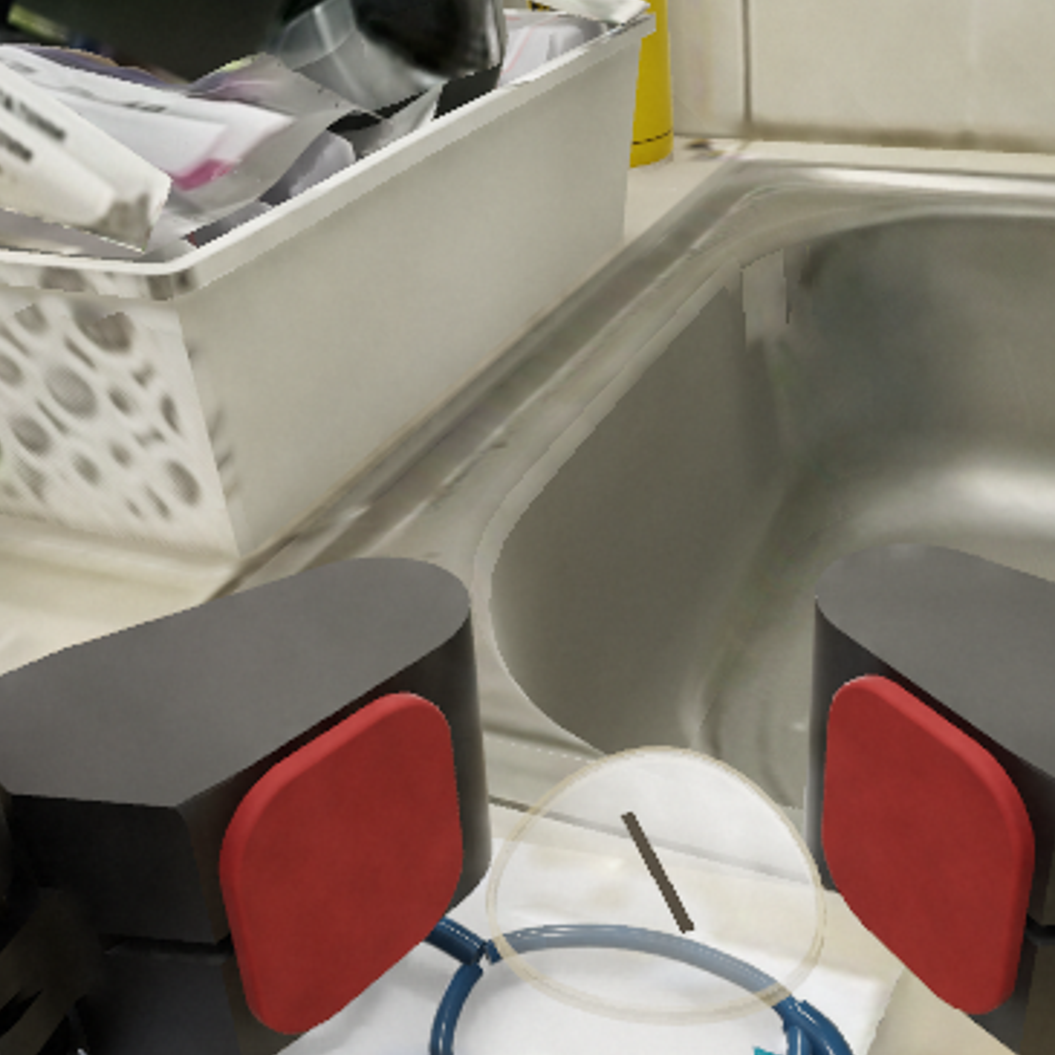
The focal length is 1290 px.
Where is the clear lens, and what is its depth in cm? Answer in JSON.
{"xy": [666, 917], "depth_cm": 15.7}
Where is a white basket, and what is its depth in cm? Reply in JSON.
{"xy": [273, 408], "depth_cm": 29.9}
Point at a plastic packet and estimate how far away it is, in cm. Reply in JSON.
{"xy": [258, 131], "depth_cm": 31.0}
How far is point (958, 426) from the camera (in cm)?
55.4
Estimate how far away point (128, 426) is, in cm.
28.7
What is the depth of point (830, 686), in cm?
15.1
